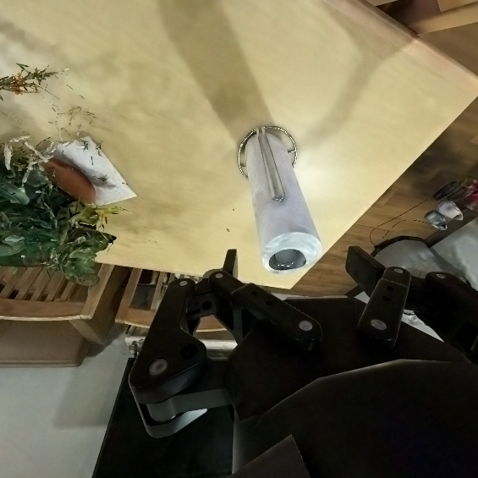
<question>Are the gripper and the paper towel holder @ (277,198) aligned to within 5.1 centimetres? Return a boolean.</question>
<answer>True</answer>
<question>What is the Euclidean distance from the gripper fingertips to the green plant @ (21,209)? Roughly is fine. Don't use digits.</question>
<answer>Forty centimetres.</answer>
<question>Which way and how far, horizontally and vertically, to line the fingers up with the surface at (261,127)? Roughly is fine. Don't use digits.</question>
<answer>Left: one centimetre, up: thirteen centimetres.</answer>
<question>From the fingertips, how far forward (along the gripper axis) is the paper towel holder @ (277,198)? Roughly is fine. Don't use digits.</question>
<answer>Seven centimetres.</answer>
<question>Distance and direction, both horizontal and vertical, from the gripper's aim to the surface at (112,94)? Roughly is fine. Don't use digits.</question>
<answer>Left: twenty-six centimetres, up: seventeen centimetres.</answer>
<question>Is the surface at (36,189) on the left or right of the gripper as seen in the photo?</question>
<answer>Left.</answer>
